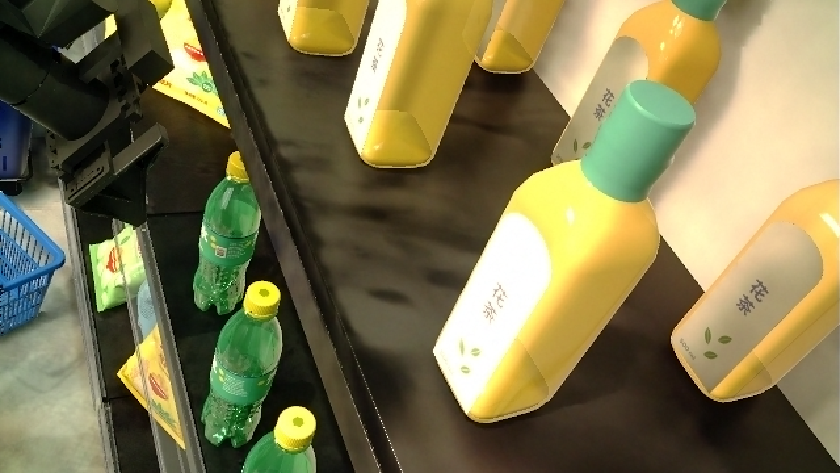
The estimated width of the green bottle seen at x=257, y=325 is 6 cm.
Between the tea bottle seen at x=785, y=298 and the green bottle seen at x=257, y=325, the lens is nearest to the tea bottle.
